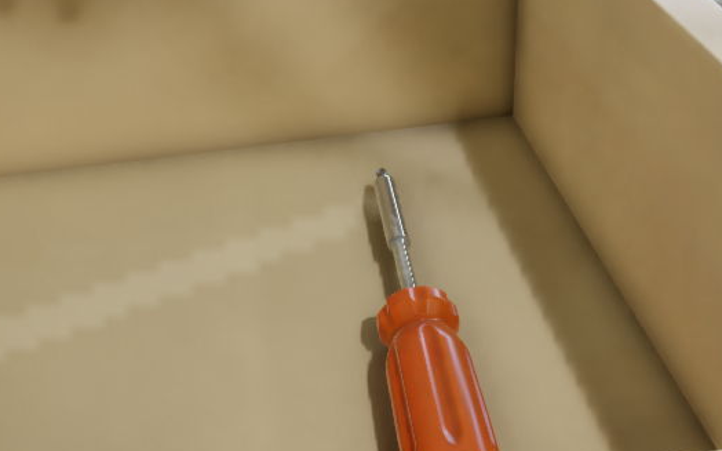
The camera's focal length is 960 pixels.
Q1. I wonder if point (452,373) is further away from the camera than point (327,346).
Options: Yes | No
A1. No

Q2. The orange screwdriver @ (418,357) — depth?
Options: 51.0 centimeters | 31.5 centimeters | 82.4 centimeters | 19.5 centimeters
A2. 31.5 centimeters

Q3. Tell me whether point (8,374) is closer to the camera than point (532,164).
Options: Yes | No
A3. Yes

